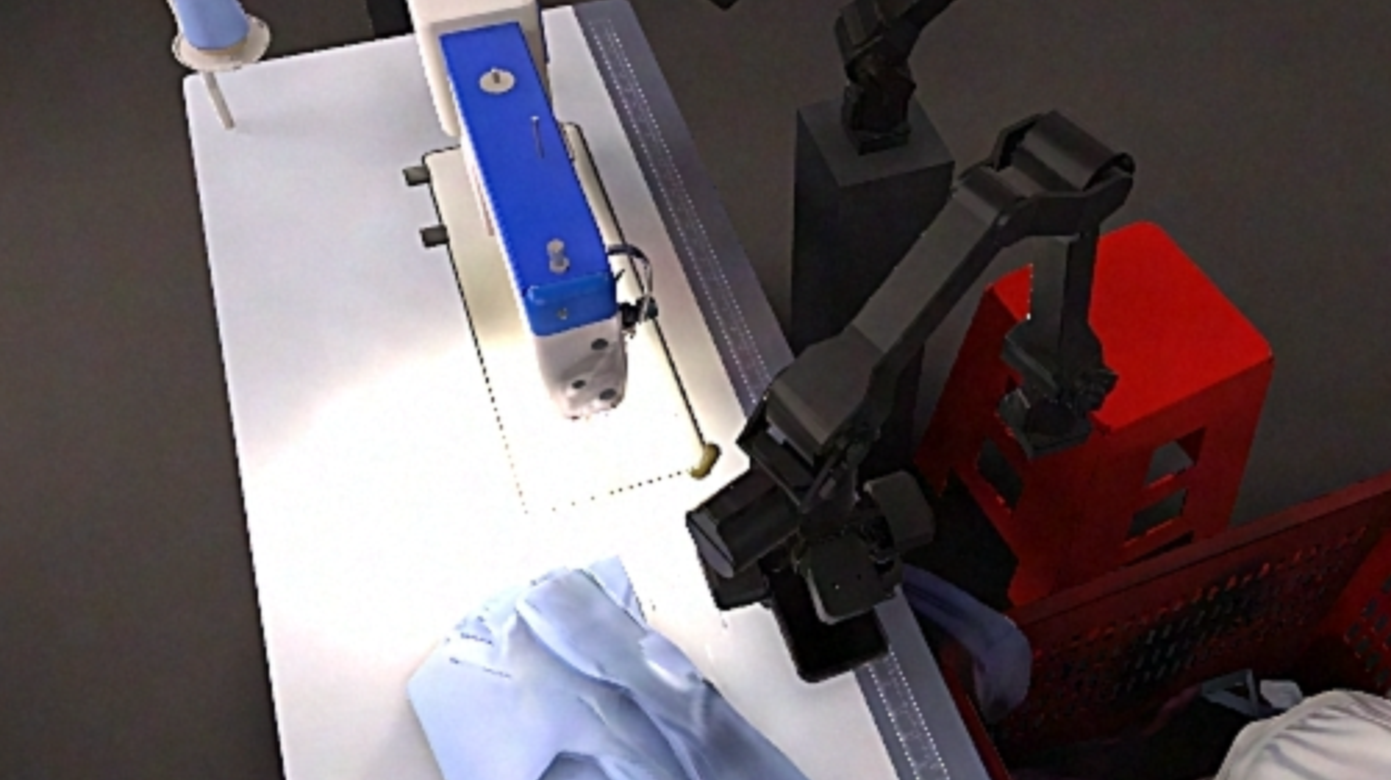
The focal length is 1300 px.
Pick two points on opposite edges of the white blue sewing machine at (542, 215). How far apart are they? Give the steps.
Actual size ≈ 17.5 cm
Endpoints: (449, 251), (604, 192)
Size in pixels = sqrt((604 - 449)^2 + (251 - 192)^2) = 166 px
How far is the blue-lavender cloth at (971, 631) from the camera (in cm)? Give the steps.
Actual size ≈ 16.6 cm
Endpoints: (928, 571), (1021, 701)
Size in pixels = sqrt((1021 - 928)^2 + (701 - 571)^2) = 160 px
Distance from the camera = focal length * actual size / size in pixels = 1300 * 16.6 / 160 = 134.9 cm
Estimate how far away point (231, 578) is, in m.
1.930
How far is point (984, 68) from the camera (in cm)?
274.4
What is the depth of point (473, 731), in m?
1.015
